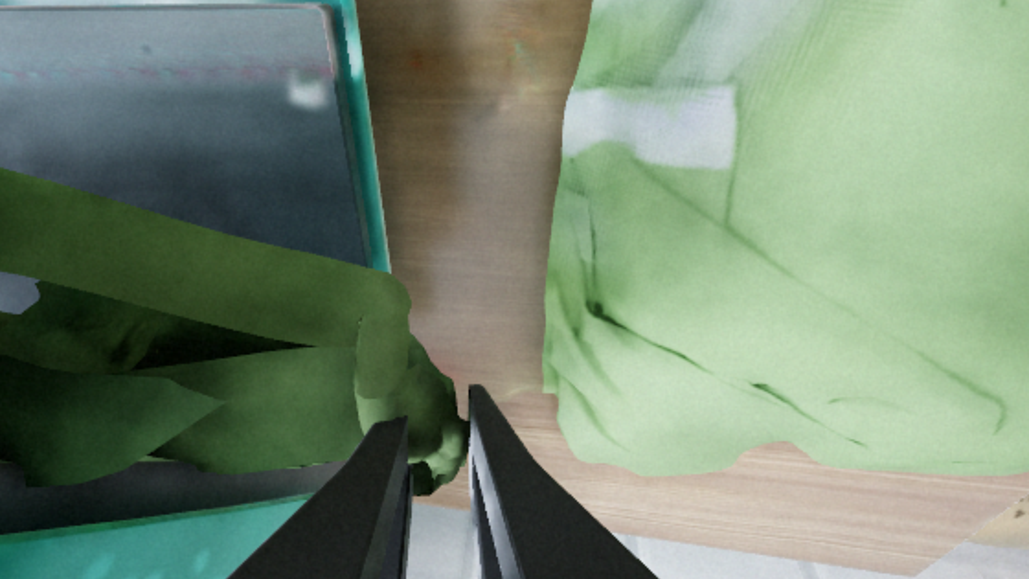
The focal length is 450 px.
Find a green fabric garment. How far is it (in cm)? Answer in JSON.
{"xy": [158, 302], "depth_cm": 8.3}
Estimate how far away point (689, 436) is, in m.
0.252
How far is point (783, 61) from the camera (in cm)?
12.6
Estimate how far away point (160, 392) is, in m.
0.071
